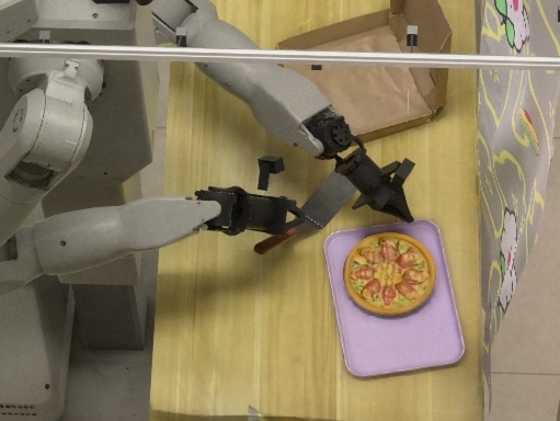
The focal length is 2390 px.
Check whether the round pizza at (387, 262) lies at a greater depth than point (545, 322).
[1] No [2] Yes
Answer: [1] No
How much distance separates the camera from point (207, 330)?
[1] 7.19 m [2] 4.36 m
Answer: [2] 4.36 m
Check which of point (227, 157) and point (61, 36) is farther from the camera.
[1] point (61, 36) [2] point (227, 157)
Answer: [2] point (227, 157)
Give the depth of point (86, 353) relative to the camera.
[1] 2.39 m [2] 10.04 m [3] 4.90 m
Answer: [3] 4.90 m
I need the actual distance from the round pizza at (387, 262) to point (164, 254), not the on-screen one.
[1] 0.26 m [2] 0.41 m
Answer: [2] 0.41 m
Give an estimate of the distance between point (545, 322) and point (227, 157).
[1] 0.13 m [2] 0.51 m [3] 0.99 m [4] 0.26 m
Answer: [3] 0.99 m
